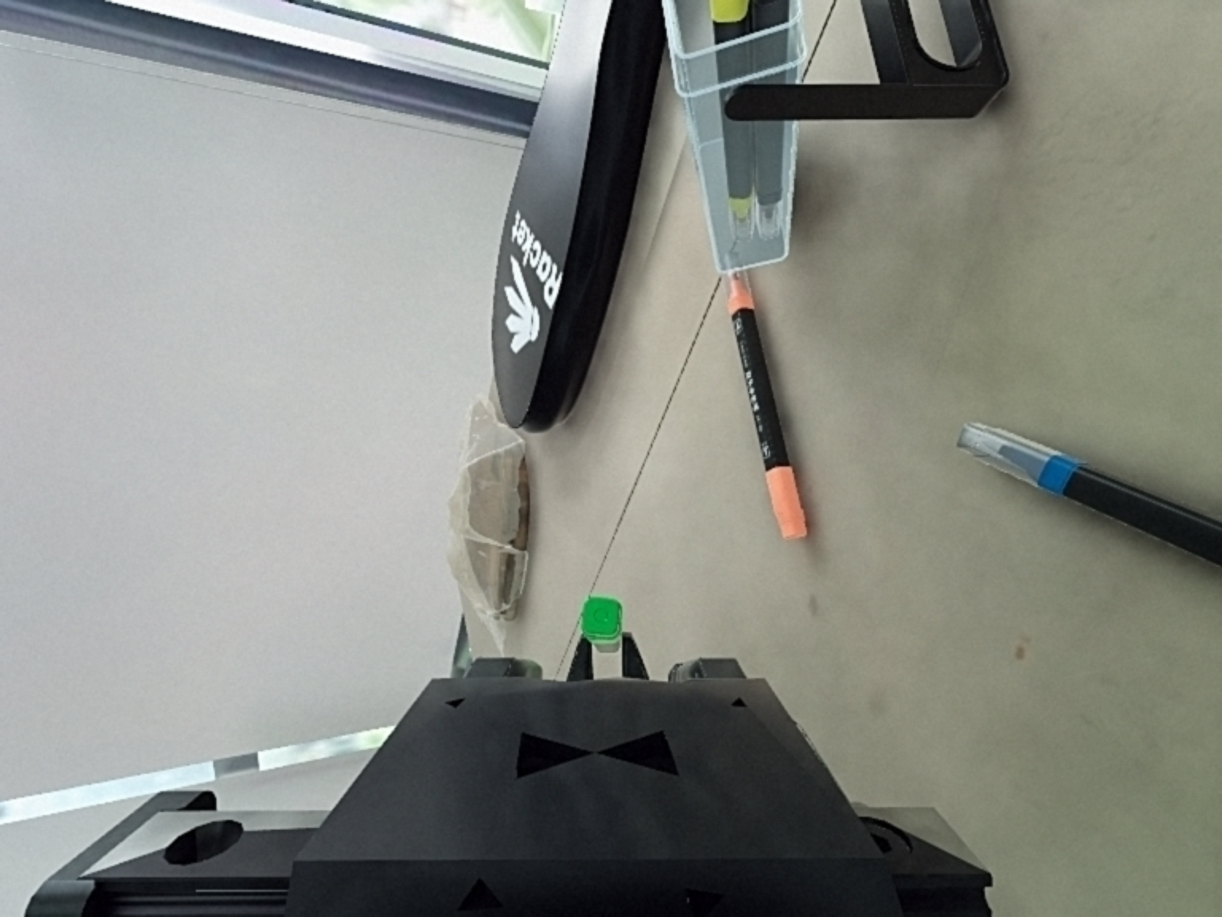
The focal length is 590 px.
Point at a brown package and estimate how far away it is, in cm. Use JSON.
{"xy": [487, 537], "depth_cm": 62.0}
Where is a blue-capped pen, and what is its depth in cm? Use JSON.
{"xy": [1154, 519], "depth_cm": 14.9}
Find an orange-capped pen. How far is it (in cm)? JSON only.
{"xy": [780, 492], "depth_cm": 27.1}
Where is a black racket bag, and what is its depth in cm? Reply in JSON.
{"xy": [541, 323], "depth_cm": 46.5}
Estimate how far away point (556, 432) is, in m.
0.573
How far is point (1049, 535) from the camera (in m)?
0.182
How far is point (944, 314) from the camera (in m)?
0.212
